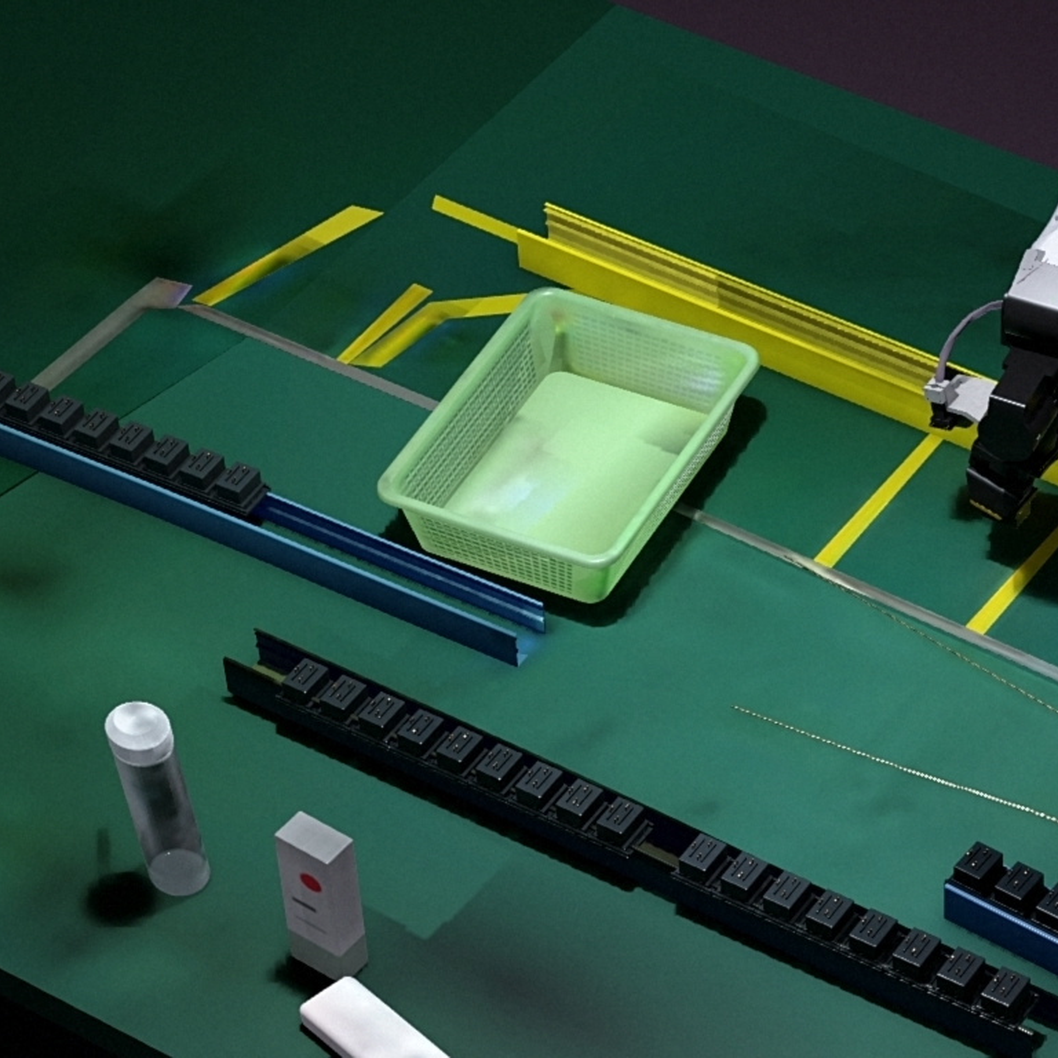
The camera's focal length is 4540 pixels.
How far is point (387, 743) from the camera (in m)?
4.19
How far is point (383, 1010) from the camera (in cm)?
398.0
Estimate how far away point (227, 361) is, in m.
4.67
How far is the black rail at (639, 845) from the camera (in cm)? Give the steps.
Actual span ≈ 6.5 cm
Edge pixels: (626, 875), (656, 810)
Span in pixels = sqrt((656 - 626)^2 + (875 - 810)^2) = 72 px
Depth = focal length * actual span / span in pixels = 4540 * 6.5 / 72 = 409.9 cm
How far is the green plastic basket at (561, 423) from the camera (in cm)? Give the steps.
Actual span ≈ 25.5 cm
Edge pixels: (471, 362), (670, 508)
Span in pixels = sqrt((670 - 471)^2 + (508 - 362)^2) = 247 px
Depth = focal length * actual span / span in pixels = 4540 * 25.5 / 247 = 468.7 cm
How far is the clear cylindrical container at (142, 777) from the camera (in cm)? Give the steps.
Actual span ≈ 5.5 cm
Edge pixels: (129, 807), (187, 790)
Span in pixels = sqrt((187 - 129)^2 + (807 - 790)^2) = 60 px
Depth = focal length * actual span / span in pixels = 4540 * 5.5 / 60 = 416.2 cm
